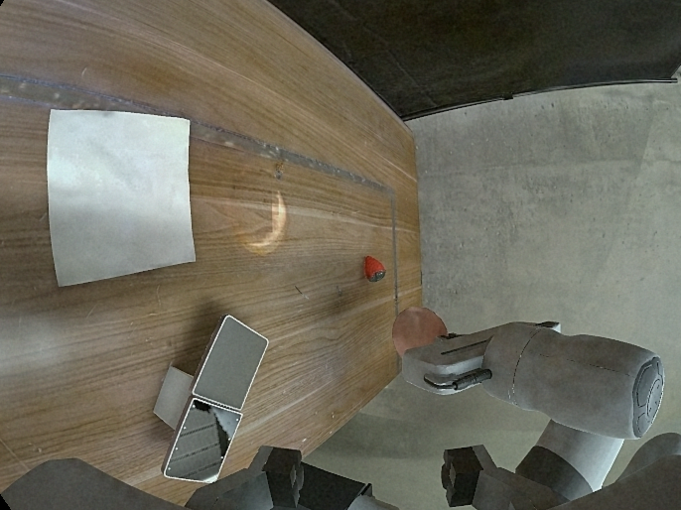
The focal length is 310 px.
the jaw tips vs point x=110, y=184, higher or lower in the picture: Lower.
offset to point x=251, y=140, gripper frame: Left: 0.15 metres, up: 0.22 metres, forward: 0.26 metres.
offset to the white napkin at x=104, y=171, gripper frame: Left: 0.23 metres, up: 0.15 metres, forward: 0.09 metres.
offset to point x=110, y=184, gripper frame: Left: 0.23 metres, up: 0.14 metres, forward: 0.10 metres.
